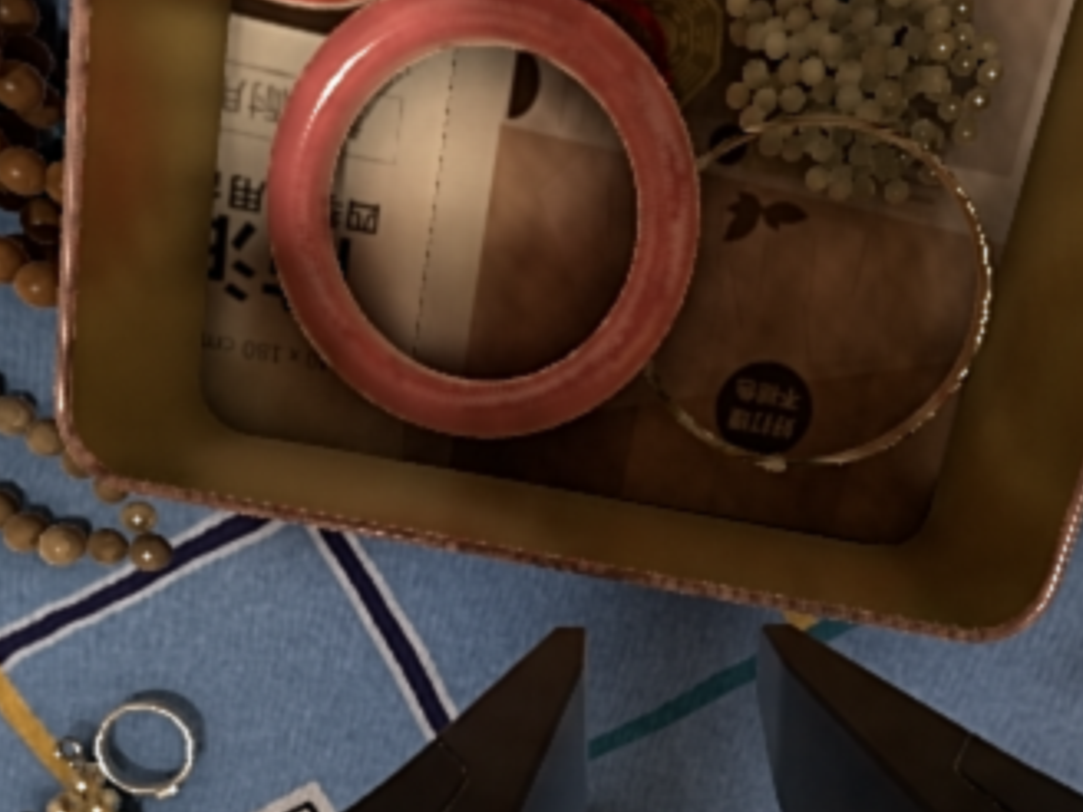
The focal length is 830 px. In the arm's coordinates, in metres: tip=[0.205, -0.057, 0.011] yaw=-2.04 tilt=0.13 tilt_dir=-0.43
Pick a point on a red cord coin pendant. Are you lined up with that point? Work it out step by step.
Red cord coin pendant: pixel (668, 18)
Spot straight below the gripper: (648, 527)
Gap right in the image ≈ 0.004 m
Gap up in the image ≈ 0.098 m
Image right, in the arm's axes = (cos(yaw), sin(yaw)) = (cos(-2.04), sin(-2.04)) = (-0.452, -0.892)
Image up, in the arm's axes = (-sin(yaw), cos(yaw)) = (0.892, -0.452)
Move = gap right * image right + gap up * image up = 0.004 * (-0.452, -0.892) + 0.098 * (0.892, -0.452) = (0.086, -0.048) m
Target = tip + move = (0.205, -0.057) + (0.086, -0.048) = (0.291, -0.105) m
Distance to move = sqrt(0.086^2 + (-0.048)^2) = 0.098 m
Lined up (within 0.02 m)? 0.098 >= 0.02, so no
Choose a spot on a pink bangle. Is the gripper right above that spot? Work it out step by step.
Pink bangle: pixel (543, 8)
Spot straight below the gripper: (648, 527)
Gap right in the image ≈ -0.018 m
Gap up in the image ≈ 0.094 m
Image right, in the arm's axes = (cos(yaw), sin(yaw)) = (cos(-2.04), sin(-2.04)) = (-0.452, -0.892)
Image up, in the arm's axes = (-sin(yaw), cos(yaw)) = (0.892, -0.452)
Move = gap right * image right + gap up * image up = -0.018 * (-0.452, -0.892) + 0.094 * (0.892, -0.452) = (0.092, -0.026) m
Target = tip + move = (0.205, -0.057) + (0.092, -0.026) = (0.297, -0.083) m
Distance to move = sqrt(0.092^2 + (-0.026)^2) = 0.096 m
Lined up (within 0.02 m)? 0.096 >= 0.02, so no
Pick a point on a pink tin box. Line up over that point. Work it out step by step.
Pink tin box: pixel (150, 183)
Spot straight below the gripper: (648, 527)
Gap right in the image ≈ -0.082 m
Gap up in the image ≈ 0.068 m
Image right, in the arm's axes = (cos(yaw), sin(yaw)) = (cos(-2.04), sin(-2.04)) = (-0.452, -0.892)
Image up, in the arm's axes = (-sin(yaw), cos(yaw)) = (0.892, -0.452)
Move = gap right * image right + gap up * image up = -0.082 * (-0.452, -0.892) + 0.068 * (0.892, -0.452) = (0.098, 0.042) m
Target = tip + move = (0.205, -0.057) + (0.098, 0.042) = (0.303, -0.015) m
Distance to move = sqrt(0.098^2 + 0.042^2) = 0.107 m
Lined up before the move (within 0.02 m)? 0.107 >= 0.02, so no
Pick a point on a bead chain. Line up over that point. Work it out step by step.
Bead chain: pixel (873, 94)
Spot straight below the gripper: (648, 527)
Gap right in the image ≈ 0.040 m
Gap up in the image ≈ 0.083 m
Image right, in the arm's axes = (cos(yaw), sin(yaw)) = (cos(-2.04), sin(-2.04)) = (-0.452, -0.892)
Image up, in the arm's axes = (-sin(yaw), cos(yaw)) = (0.892, -0.452)
Move = gap right * image right + gap up * image up = 0.040 * (-0.452, -0.892) + 0.083 * (0.892, -0.452) = (0.056, -0.073) m
Target = tip + move = (0.205, -0.057) + (0.056, -0.073) = (0.261, -0.130) m
Distance to move = sqrt(0.056^2 + (-0.073)^2) = 0.092 m
Lined up before the move (within 0.02 m)? 0.092 >= 0.02, so no
